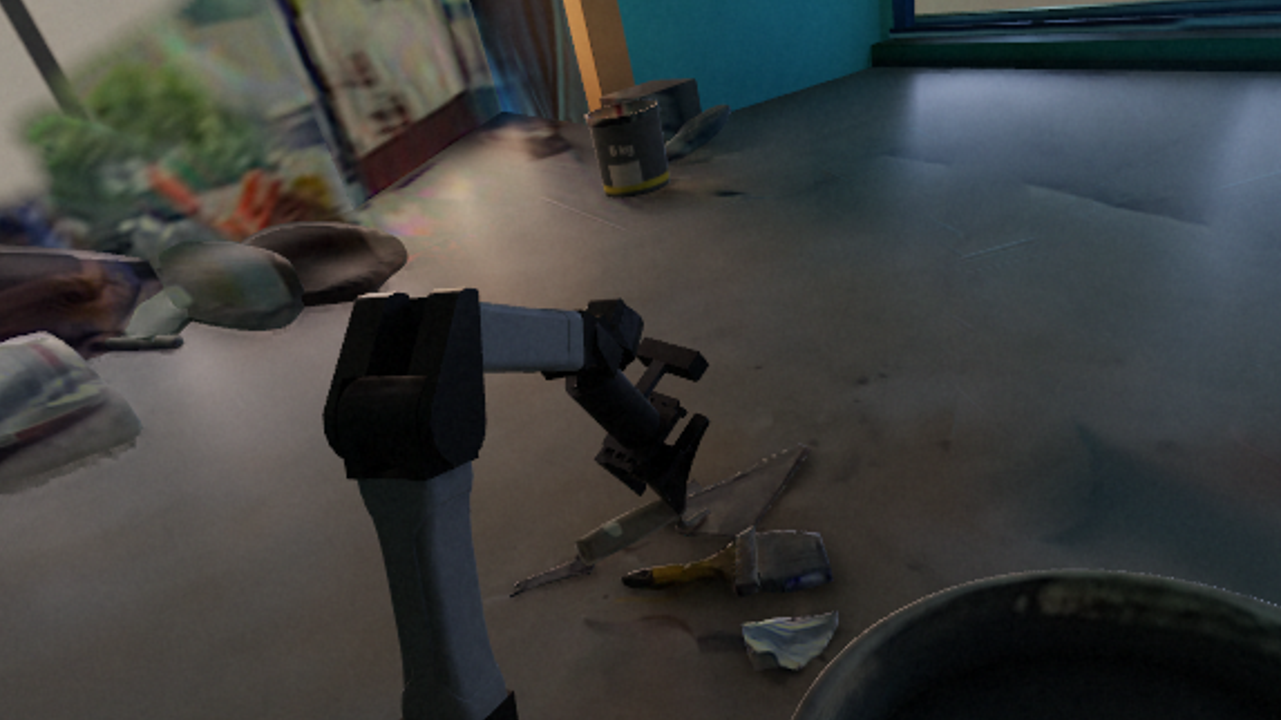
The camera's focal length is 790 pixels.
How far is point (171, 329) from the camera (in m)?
2.06
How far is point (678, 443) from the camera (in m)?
0.89
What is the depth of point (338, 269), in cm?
228.2
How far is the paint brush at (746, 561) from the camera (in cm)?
91.6
